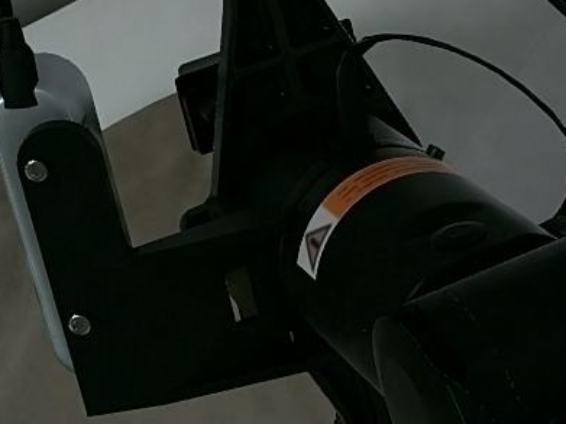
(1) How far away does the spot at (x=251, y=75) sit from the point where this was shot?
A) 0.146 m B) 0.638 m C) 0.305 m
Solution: B) 0.638 m
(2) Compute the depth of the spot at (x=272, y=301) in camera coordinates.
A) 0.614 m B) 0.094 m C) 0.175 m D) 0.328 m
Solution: A) 0.614 m
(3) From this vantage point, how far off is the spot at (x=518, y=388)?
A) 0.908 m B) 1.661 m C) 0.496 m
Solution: C) 0.496 m
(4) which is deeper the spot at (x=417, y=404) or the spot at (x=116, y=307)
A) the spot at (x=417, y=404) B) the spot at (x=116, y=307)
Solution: B) the spot at (x=116, y=307)
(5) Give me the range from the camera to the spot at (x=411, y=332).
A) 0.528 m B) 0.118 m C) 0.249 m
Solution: A) 0.528 m
